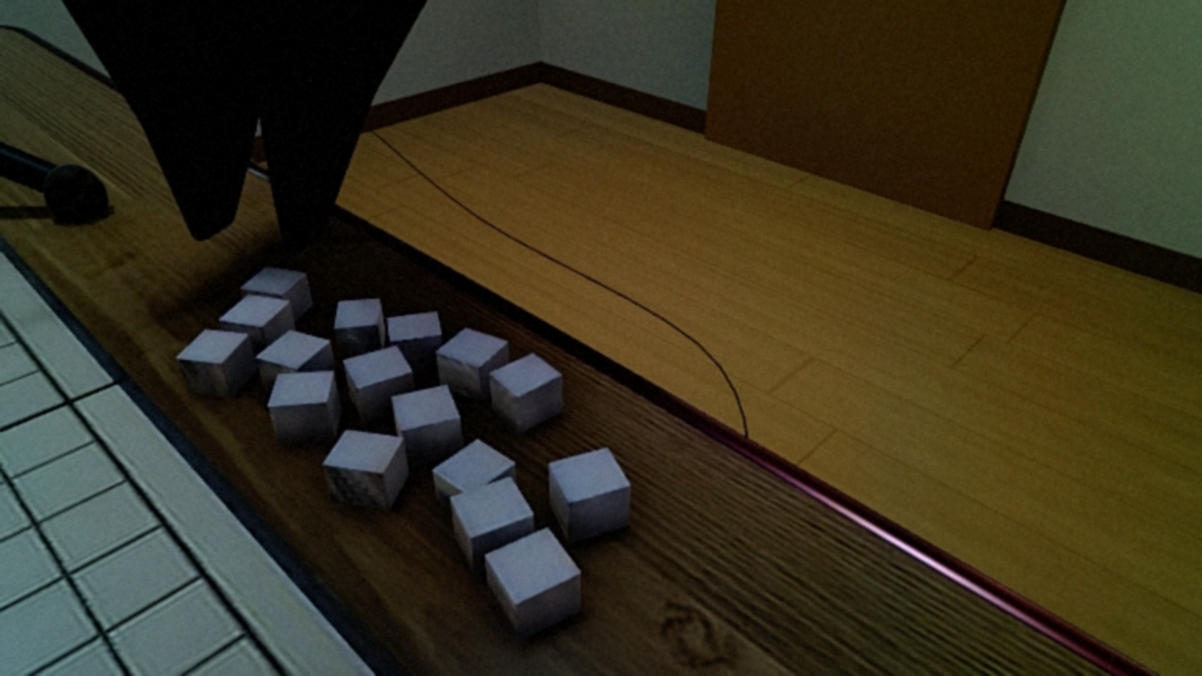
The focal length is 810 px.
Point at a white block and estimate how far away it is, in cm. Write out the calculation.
Location: (212, 368)
Edges: (213, 395), (221, 331)
Apparent size = √((221 - 213)² + (395 - 331)²) = 64 px
Actual size ≈ 1.4 cm
Depth = focal length × actual size / apparent size = 810 × 1.4 / 64 = 17.7 cm
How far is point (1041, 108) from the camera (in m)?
1.77
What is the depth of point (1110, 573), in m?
1.08
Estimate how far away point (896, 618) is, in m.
0.13
